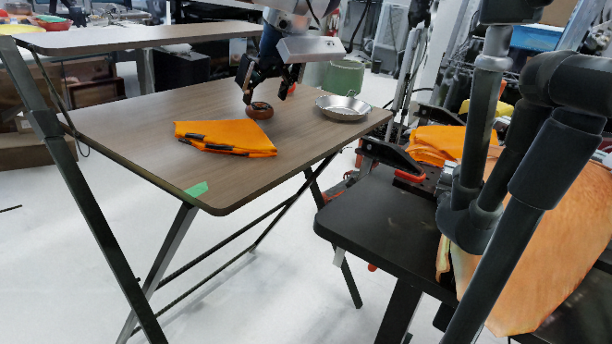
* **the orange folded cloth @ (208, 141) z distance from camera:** 0.651 meters.
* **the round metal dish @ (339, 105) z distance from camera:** 0.957 meters.
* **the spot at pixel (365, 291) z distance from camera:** 1.370 meters.
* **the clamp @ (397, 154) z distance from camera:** 0.532 meters.
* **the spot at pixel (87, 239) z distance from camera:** 1.399 meters.
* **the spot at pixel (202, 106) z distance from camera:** 0.839 meters.
